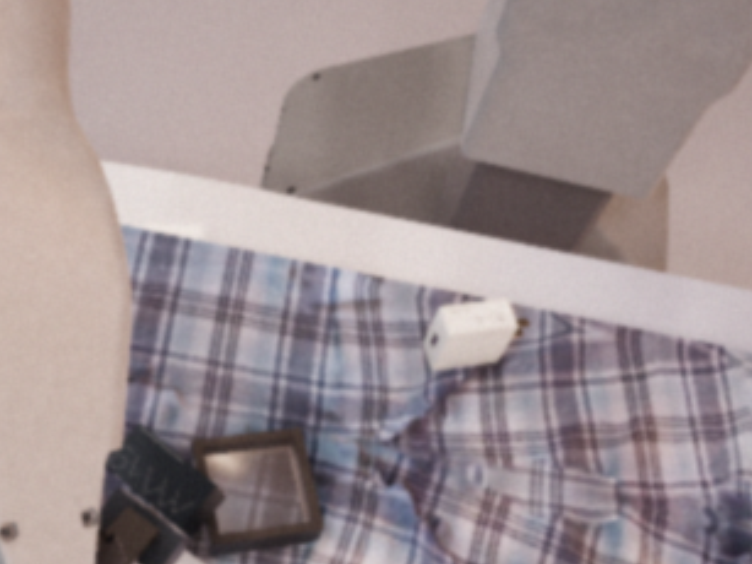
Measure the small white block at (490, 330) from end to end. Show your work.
True size ≈ 7.0 cm
Edges: (424, 340), (528, 325)
Size in pixels = √((528 − 424)² + (340 − 325)²) = 105 px
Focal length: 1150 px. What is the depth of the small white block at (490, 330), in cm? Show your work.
Distance from the camera = focal length × true size ÷ size in pixels = 1150 × 7.0 ÷ 105 = 76.7 cm
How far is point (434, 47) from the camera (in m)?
1.329
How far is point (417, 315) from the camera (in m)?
0.799
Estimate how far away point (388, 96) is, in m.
1.320
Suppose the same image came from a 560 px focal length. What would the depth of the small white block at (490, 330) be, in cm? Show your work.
Distance from the camera = focal length × true size ÷ size in pixels = 560 × 7.0 ÷ 105 = 37.3 cm
